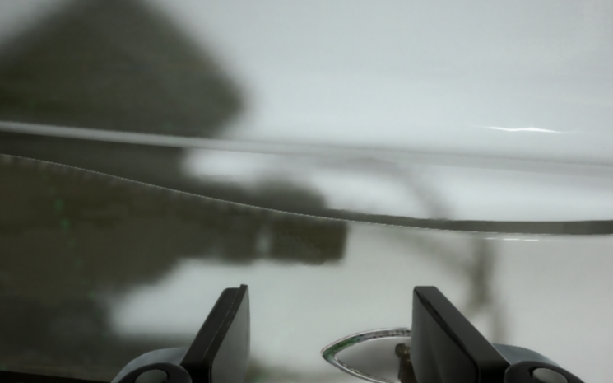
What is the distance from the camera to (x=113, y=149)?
6.95 inches

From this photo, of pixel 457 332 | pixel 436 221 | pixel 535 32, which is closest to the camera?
pixel 457 332

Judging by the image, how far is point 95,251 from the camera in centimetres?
17.1

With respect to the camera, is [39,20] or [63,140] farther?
[63,140]

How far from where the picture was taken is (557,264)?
0.509 feet

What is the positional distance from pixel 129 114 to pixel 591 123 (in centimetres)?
17.9

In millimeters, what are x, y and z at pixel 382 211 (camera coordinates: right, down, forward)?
(36, 9, 175)

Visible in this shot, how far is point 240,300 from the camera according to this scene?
0.089 m

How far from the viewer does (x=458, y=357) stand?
0.071 meters

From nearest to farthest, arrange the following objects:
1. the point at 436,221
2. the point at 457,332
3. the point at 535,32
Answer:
the point at 457,332 < the point at 535,32 < the point at 436,221

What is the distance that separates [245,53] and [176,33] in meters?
0.031

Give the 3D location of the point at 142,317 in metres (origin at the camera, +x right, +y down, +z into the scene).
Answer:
(-0.083, 0.064, 0.182)

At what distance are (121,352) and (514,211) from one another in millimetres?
211

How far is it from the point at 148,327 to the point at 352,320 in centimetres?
10.3

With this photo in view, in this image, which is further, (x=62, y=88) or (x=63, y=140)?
(x=63, y=140)

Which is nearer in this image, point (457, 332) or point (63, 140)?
point (457, 332)

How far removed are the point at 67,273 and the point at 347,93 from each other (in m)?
0.158

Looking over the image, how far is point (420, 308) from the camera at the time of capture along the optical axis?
0.091m

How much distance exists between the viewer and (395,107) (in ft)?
0.458

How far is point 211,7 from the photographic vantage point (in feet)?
0.492

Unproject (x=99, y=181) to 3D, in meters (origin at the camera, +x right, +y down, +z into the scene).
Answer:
(-0.091, -0.004, 0.158)

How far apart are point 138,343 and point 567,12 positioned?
0.245 m

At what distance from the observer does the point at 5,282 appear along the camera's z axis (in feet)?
0.595
